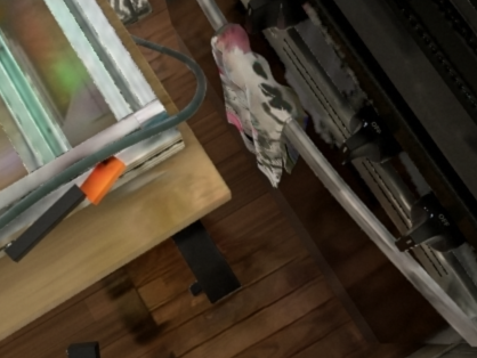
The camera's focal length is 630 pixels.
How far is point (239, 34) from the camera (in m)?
0.657
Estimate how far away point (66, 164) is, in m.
0.522
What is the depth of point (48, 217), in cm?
49.2
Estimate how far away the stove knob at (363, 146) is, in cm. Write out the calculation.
Actual size ≈ 4.4 cm
Edge pixels: (349, 125), (376, 164)
Size in pixels = √((376 − 349)² + (164 − 125)²) = 47 px
Distance from the camera = focal length × actual size / size in pixels = 630 × 4.4 / 47 = 59.0 cm
